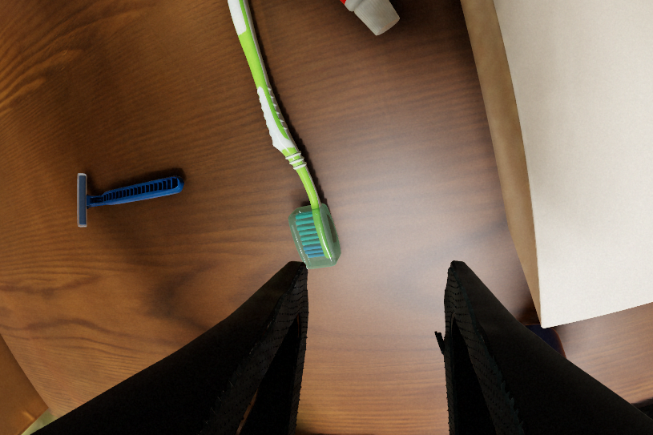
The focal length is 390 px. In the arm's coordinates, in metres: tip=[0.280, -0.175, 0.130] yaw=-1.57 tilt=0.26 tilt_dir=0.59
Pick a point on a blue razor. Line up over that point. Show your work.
Blue razor: at (139, 194)
Spot straight below the gripper: (413, 165)
Gap right in the image ≈ -0.186 m
Gap up in the image ≈ -0.025 m
Image right, in the arm's axes = (cos(yaw), sin(yaw)) = (cos(-1.57), sin(-1.57)) = (0.001, -1.000)
Image up, in the arm's axes = (-sin(yaw), cos(yaw)) = (1.000, 0.001)
Move = gap right × image right + gap up × image up = -0.186 × (0.001, -1.000) + (-0.025) × (1.000, 0.001) = (-0.025, 0.186) m
Goal = tip + move = (0.280, -0.175) + (-0.025, 0.186) = (0.255, 0.011) m
Length of the move = √((-0.025)² + 0.186²) = 0.188 m
Lined up before moving (within 0.02 m)? 0.188 ≥ 0.02, so no
